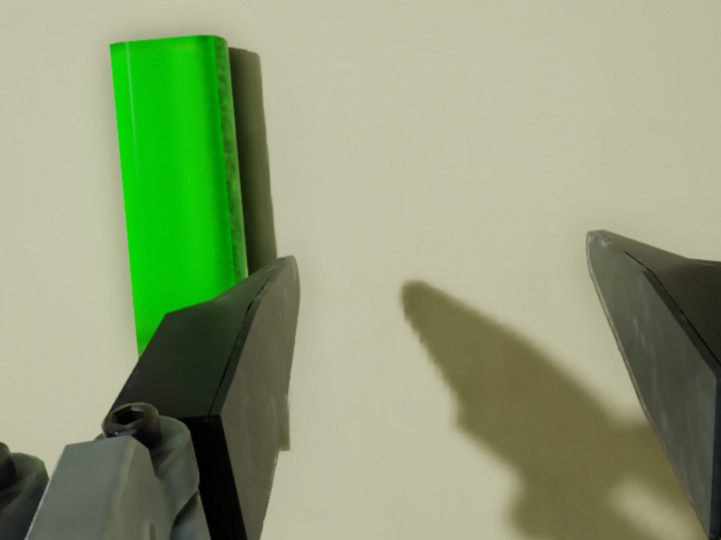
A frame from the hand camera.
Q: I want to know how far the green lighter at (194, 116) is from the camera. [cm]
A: Around 16.0 cm
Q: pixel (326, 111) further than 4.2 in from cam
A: Yes
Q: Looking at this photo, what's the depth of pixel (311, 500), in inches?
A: Around 6.9 in
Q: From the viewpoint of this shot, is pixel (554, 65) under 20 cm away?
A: Yes
